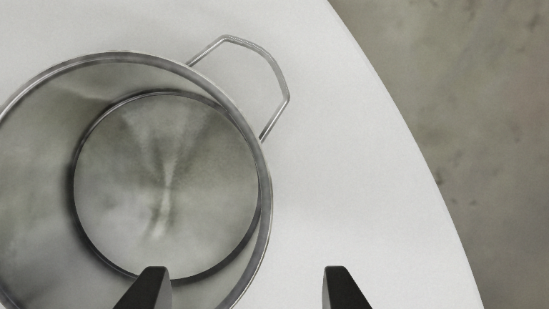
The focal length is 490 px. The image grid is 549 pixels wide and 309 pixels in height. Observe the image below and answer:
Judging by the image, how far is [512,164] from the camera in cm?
97.7

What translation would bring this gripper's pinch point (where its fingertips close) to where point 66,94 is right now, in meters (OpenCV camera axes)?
(-0.068, -0.047, 0.074)

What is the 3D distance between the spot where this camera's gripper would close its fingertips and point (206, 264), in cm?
12.4

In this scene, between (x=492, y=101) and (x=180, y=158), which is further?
(x=492, y=101)

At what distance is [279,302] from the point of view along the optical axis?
0.22 m

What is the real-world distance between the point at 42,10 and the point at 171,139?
8.1 centimetres

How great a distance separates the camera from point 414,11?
97.4cm

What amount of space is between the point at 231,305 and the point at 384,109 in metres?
0.11

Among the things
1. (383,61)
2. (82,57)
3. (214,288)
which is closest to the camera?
(82,57)

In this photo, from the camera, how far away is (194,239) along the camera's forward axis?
221mm

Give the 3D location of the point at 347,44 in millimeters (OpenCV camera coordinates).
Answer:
(33, -49, 221)

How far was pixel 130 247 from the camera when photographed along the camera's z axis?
22.1cm

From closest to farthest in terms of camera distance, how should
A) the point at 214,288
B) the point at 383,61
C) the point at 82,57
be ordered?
the point at 82,57, the point at 214,288, the point at 383,61

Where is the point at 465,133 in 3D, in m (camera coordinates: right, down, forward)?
(0.376, -0.042, 0.977)

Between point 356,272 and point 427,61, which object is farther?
point 427,61

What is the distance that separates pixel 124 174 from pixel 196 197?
33mm

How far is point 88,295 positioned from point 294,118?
0.362 ft

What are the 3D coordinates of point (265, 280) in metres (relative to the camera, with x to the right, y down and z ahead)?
(-0.004, 0.056, 0.222)

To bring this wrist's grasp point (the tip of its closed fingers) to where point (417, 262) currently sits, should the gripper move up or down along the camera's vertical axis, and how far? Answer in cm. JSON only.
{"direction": "down", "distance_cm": 2.2}

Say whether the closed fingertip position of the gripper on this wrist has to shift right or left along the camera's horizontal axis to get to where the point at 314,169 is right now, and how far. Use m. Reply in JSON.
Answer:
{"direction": "right", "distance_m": 0.023}

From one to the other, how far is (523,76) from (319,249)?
0.91 metres

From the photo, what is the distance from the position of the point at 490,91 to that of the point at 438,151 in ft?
0.51

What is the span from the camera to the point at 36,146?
18.5 cm

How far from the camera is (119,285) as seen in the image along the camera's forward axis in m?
0.21

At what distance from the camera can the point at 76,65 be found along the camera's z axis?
0.15m

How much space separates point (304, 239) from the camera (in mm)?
221

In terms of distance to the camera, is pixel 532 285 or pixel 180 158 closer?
pixel 180 158
